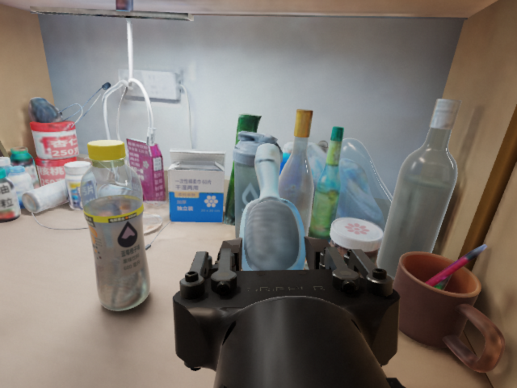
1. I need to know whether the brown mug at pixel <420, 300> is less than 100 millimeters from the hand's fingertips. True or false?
false
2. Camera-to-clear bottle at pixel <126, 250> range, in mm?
I'd say 363 millimeters.
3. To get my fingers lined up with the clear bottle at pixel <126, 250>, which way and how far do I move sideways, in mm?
Close to 182 millimeters to the left.
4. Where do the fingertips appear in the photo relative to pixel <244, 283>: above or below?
The fingertips appear above pixel <244, 283> in the photo.
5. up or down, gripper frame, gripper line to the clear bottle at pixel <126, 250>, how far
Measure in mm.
A correction of 52 millimeters down.
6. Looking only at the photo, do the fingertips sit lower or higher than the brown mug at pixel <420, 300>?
In the photo, the fingertips appear higher than the brown mug at pixel <420, 300>.
